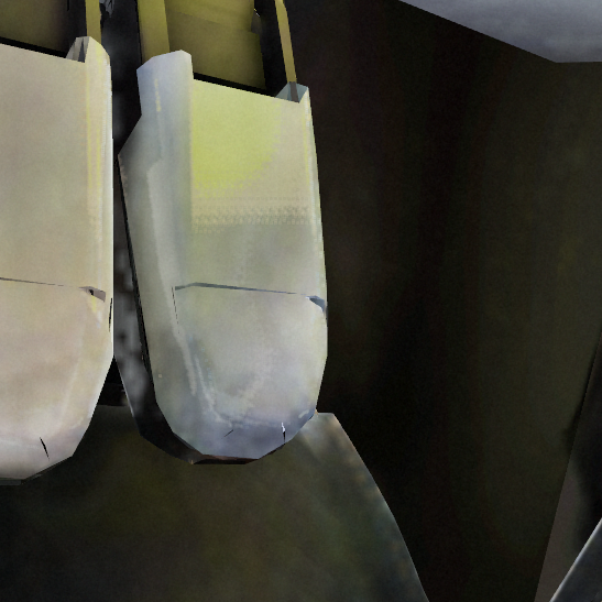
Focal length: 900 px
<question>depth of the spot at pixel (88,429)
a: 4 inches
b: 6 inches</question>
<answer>a</answer>
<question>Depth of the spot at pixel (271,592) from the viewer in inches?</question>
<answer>4 inches</answer>
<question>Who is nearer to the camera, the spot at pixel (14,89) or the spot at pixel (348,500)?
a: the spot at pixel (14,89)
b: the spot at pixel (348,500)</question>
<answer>a</answer>
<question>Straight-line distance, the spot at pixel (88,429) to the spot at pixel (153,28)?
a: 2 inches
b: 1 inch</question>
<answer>a</answer>
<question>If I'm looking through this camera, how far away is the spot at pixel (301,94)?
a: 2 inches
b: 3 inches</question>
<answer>b</answer>
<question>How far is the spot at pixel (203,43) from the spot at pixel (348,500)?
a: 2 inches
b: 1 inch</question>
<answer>a</answer>
